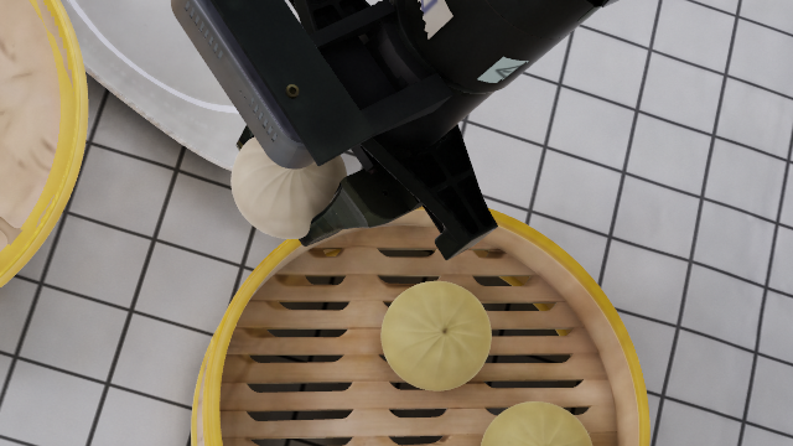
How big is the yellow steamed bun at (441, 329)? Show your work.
Real size ≈ 5.4 cm
Edge pixels: (397, 374), (475, 296)
Size in the image = √((475 − 397)² + (374 − 296)²) = 110 px
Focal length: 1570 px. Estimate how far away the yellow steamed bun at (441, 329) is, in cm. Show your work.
Depth = focal length × real size ÷ size in the image = 1570 × 5.4 ÷ 110 = 77.1 cm
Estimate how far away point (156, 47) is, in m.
0.837
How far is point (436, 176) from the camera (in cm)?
65.6
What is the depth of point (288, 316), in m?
0.789
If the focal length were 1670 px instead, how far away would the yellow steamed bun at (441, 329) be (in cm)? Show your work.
Depth = focal length × real size ÷ size in the image = 1670 × 5.4 ÷ 110 = 82.0 cm
